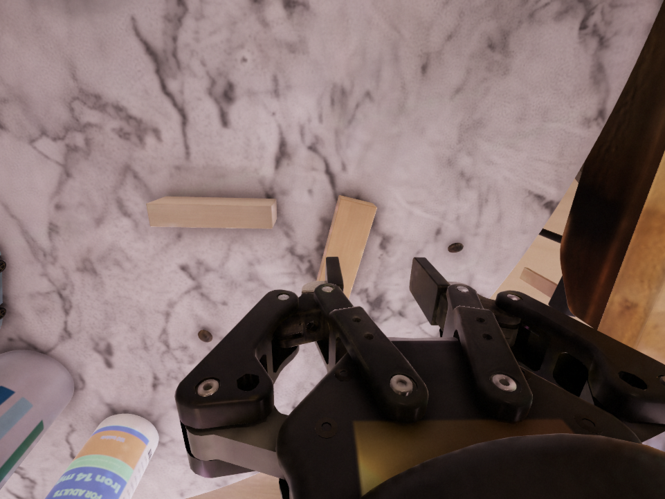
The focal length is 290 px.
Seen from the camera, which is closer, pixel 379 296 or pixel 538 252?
pixel 379 296

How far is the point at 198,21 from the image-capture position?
163mm

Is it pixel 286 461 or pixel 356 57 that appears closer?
pixel 286 461

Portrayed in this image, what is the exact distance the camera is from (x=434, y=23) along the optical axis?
0.565 ft

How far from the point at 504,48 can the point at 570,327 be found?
0.555 ft

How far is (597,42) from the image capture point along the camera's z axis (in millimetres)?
182

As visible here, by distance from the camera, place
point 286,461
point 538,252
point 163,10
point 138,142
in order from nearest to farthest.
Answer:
point 286,461
point 163,10
point 138,142
point 538,252

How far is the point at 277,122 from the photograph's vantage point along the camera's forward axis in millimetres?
184

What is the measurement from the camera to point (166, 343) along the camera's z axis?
0.24 metres

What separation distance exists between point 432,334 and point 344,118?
0.611 feet

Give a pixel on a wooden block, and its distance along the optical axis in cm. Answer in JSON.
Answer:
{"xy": [234, 210], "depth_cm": 17.6}

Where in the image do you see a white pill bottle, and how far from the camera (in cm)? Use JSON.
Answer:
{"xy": [88, 483], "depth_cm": 20.3}

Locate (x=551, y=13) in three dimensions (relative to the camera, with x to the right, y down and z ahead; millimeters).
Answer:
(129, -139, 175)

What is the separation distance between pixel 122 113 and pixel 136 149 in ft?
0.07

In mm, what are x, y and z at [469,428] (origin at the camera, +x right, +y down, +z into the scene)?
(31, 41, 67)

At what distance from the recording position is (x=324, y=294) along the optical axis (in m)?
0.12

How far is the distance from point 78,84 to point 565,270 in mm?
390

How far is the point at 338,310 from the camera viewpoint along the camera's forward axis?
0.323 feet

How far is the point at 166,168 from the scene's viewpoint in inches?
7.45
